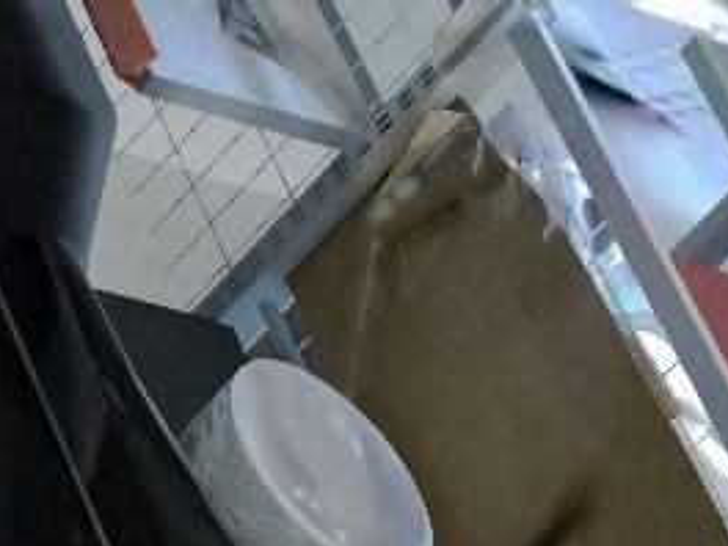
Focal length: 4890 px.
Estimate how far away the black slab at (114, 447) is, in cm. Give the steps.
True size ~ 9.5 cm
Opposite edges: (71, 472), (162, 421)
Size in the image = sqrt((162 - 71)**2 + (472 - 421)**2) = 104 px
Distance = focal length * true size / size in the image = 4890 * 9.5 / 104 = 446.7 cm
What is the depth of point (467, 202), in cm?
451.3
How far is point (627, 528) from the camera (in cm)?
428.9
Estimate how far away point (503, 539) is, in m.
4.398
